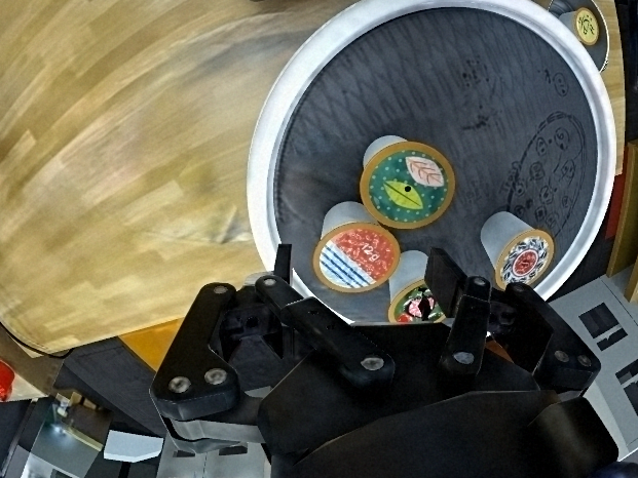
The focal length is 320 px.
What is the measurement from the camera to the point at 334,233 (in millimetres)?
173

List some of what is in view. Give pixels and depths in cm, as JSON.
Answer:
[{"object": "cup", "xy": [348, 228], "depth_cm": 17.1}]

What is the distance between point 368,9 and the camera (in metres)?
0.136

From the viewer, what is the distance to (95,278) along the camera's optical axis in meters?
0.481

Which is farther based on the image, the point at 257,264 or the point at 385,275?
the point at 257,264

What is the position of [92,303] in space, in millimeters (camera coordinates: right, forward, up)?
(-450, 515, -123)

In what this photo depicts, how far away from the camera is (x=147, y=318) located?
53.7cm

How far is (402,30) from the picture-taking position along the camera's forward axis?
15.2 cm

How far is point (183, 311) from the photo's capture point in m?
0.527

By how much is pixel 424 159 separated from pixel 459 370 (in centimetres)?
11.0

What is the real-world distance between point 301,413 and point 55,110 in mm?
498

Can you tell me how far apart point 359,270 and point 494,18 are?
18.2 centimetres

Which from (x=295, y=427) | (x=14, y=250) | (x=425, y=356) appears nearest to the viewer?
(x=295, y=427)

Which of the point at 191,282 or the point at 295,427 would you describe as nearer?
the point at 295,427

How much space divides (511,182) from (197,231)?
396 millimetres

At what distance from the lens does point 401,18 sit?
148mm

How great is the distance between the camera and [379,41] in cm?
15.6

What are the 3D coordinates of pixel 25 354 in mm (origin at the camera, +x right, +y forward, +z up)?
(-940, 661, -358)
